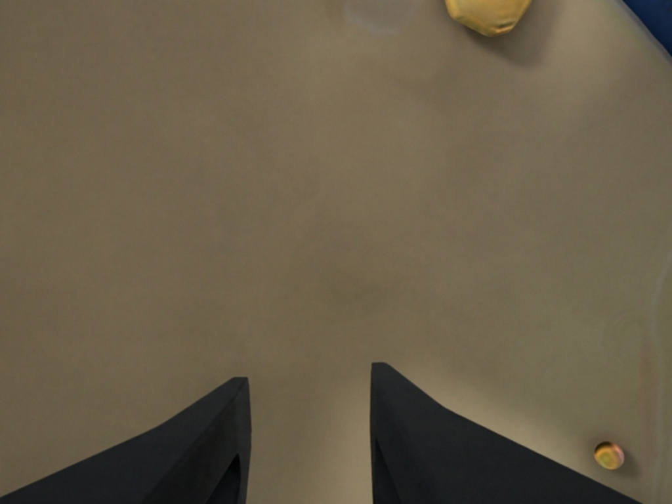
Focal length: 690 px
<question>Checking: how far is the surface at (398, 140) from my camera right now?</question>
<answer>About 6.1 inches.</answer>
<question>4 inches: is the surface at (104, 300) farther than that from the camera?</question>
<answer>Yes.</answer>
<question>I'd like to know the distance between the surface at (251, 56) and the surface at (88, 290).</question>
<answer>About 2.7 inches.</answer>
